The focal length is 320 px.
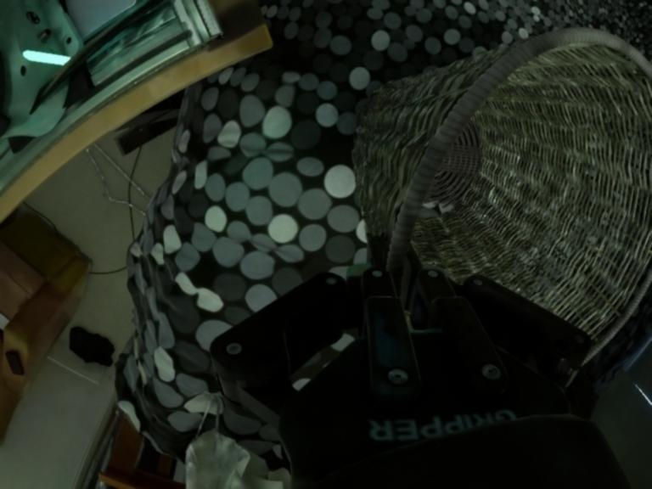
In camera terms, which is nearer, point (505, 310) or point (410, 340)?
point (410, 340)

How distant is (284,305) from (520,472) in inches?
3.36

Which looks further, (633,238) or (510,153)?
(510,153)

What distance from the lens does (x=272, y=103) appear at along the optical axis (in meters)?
0.390

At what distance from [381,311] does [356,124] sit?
1.113 feet

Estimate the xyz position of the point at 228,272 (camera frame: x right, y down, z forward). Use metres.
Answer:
(-0.148, 0.042, 0.473)

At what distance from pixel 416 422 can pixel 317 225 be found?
1.248ft

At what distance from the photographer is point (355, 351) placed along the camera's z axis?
0.088m

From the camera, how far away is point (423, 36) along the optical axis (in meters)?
0.339

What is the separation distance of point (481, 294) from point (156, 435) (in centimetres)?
89.3

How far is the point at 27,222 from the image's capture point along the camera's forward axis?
103.4cm

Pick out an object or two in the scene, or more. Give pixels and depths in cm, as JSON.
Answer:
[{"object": "wicker basket", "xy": [398, 115], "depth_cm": 18.6}]

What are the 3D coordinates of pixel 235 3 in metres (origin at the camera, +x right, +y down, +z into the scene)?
(-0.107, -0.284, 0.295)

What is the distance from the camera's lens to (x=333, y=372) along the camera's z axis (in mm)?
81

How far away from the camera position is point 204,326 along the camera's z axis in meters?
0.516

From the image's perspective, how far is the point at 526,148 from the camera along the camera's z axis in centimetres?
31.4

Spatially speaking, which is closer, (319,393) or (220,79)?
(319,393)

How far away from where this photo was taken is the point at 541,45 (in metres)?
0.091
